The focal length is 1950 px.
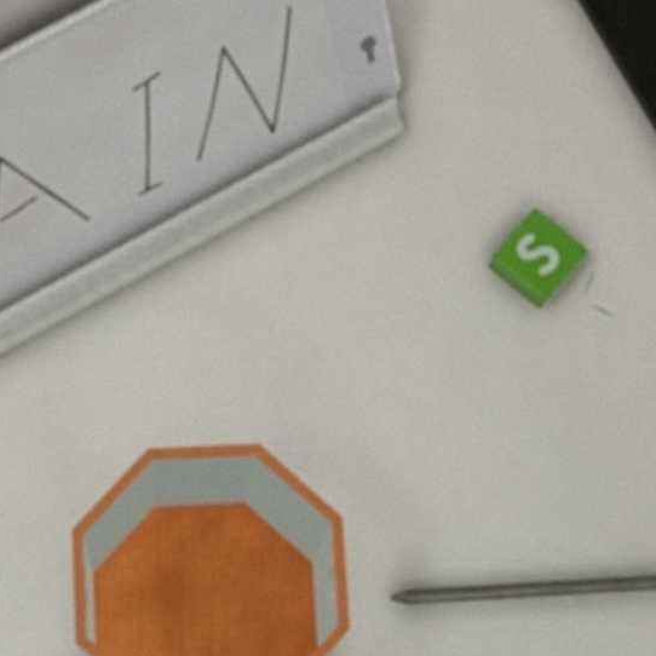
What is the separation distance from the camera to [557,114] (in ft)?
2.842

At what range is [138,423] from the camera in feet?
2.673

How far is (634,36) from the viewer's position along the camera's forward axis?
0.869 meters

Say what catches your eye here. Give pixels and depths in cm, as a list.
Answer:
- jar [205,636]: 78.8 cm

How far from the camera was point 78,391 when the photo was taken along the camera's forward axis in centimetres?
81.6

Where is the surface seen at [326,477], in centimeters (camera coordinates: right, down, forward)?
(-0.1, 6.2, 81.5)

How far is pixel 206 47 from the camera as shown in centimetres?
77.9

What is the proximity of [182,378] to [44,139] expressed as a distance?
0.120 meters

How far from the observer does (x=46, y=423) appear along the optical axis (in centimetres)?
81.1

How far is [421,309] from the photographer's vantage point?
838 mm

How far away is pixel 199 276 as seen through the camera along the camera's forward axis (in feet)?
2.735

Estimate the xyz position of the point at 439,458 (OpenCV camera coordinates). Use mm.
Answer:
(47, 55, 821)
